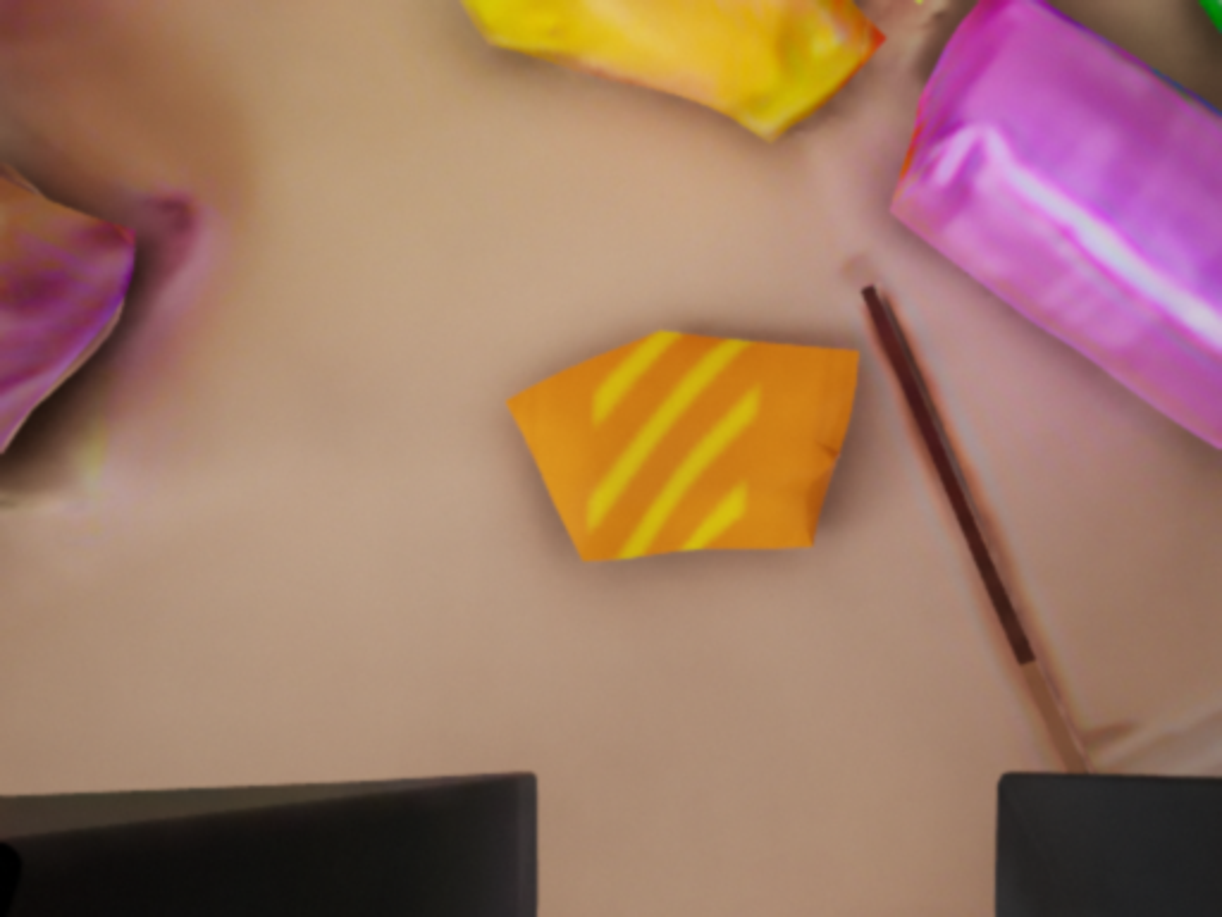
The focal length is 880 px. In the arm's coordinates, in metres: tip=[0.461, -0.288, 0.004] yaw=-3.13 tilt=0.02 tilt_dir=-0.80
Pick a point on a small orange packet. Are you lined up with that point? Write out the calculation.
Small orange packet: pixel (619, 488)
Spot straight below the gripper: (704, 668)
Gap right in the image ≈ -0.014 m
Gap up in the image ≈ 0.029 m
Image right, in the arm's axes = (cos(yaw), sin(yaw)) = (cos(-3.13), sin(-3.13)) = (-1.000, -0.012)
Image up, in the arm's axes = (-sin(yaw), cos(yaw)) = (0.012, -1.000)
Move = gap right * image right + gap up * image up = -0.014 * (-1.000, -0.012) + 0.029 * (0.012, -1.000) = (0.014, -0.029) m
Goal = tip + move = (0.461, -0.288) + (0.014, -0.029) = (0.475, -0.317) m
Length of the move = sqrt(0.014^2 + (-0.029)^2) = 0.032 m
Lined up (within 0.02 m)? 0.032 >= 0.02, so no
